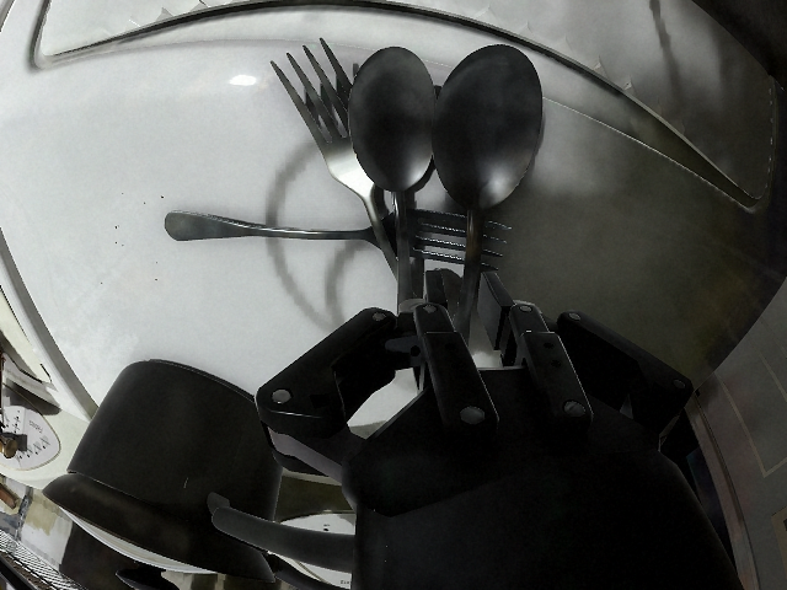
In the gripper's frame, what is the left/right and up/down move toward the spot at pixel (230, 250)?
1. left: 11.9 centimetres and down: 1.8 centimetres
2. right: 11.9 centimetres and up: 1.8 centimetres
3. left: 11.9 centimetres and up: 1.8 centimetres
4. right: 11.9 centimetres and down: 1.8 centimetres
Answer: 3. left: 11.9 centimetres and up: 1.8 centimetres
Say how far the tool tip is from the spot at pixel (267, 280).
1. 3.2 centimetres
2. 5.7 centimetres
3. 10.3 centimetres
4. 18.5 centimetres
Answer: 3. 10.3 centimetres
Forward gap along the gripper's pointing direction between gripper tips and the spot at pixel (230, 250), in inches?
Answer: 0.3 inches
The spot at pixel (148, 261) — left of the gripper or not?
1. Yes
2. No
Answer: 1. Yes
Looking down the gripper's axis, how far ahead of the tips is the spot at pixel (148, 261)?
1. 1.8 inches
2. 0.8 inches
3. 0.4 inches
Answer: 3. 0.4 inches
